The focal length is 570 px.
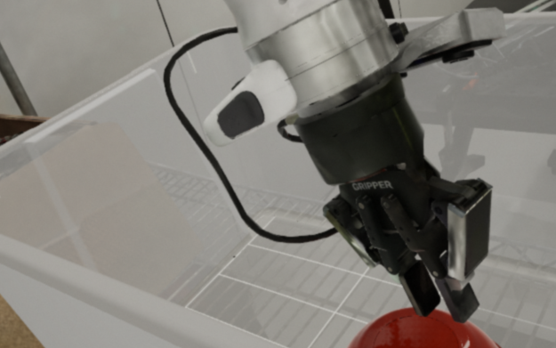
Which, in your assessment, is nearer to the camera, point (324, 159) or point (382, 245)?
point (324, 159)

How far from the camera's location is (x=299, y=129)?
1.196 ft

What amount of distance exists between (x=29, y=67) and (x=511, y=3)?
1004 millimetres

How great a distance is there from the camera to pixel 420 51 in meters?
0.37

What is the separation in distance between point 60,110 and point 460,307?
3.589 ft

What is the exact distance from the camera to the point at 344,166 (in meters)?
0.35

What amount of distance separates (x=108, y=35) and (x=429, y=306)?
3.677 feet

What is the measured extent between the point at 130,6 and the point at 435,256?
3.864 feet

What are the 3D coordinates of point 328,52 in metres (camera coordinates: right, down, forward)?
(0.029, -0.068, 0.321)

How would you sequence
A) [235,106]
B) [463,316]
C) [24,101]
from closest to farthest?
[235,106] < [463,316] < [24,101]

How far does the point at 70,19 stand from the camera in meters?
1.25

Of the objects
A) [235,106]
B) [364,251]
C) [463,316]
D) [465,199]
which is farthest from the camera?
[364,251]

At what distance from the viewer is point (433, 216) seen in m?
0.37

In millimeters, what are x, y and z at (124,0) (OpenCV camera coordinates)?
(-364, -410, 1340)

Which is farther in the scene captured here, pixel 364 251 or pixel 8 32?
pixel 8 32

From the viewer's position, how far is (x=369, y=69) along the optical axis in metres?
0.33

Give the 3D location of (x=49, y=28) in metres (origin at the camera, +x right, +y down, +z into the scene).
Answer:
(-0.490, -0.311, 1.215)

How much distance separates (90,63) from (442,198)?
1.13 meters

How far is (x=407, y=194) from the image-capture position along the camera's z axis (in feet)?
1.17

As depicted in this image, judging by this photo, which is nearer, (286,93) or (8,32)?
(286,93)

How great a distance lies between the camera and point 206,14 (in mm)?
1537

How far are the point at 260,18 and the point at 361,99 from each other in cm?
7.6

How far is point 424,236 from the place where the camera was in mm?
369
